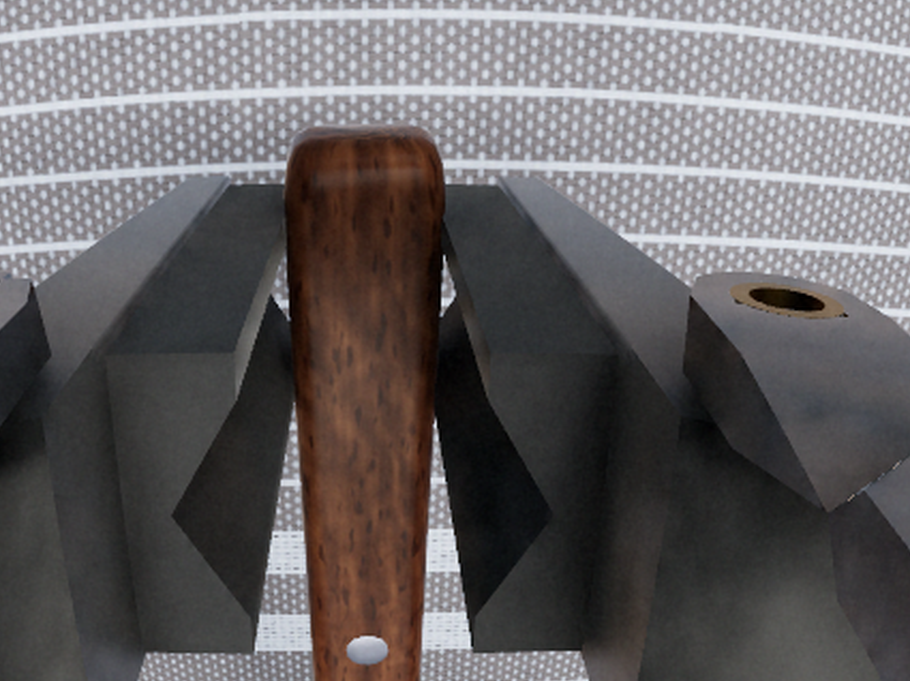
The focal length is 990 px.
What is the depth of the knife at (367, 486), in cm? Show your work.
True size ≈ 1.4 cm
Edges: (299, 486), (430, 486)
Size in pixels = 430 − 299 = 131 px
Depth = focal length × true size / size in pixels = 990 × 1.4 / 131 = 10.6 cm
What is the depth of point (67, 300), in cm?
6.1
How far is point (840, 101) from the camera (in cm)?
15.1
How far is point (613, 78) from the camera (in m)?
0.15
